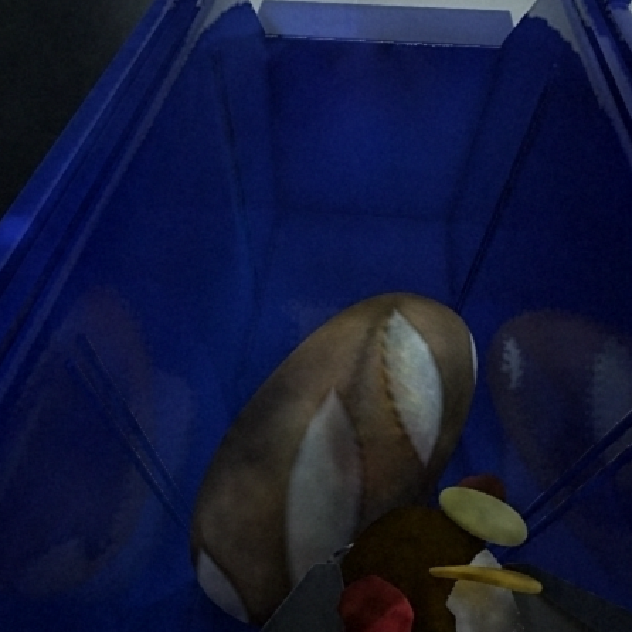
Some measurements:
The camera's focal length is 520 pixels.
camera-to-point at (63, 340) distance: 9.5 centimeters.
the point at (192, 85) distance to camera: 16.1 centimeters.
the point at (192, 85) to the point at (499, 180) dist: 12.4 centimeters.
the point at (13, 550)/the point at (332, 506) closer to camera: The point at (13, 550).
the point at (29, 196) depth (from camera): 10.1 centimeters.
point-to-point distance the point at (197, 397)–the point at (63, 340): 8.2 centimeters.
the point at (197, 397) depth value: 17.3 centimeters.
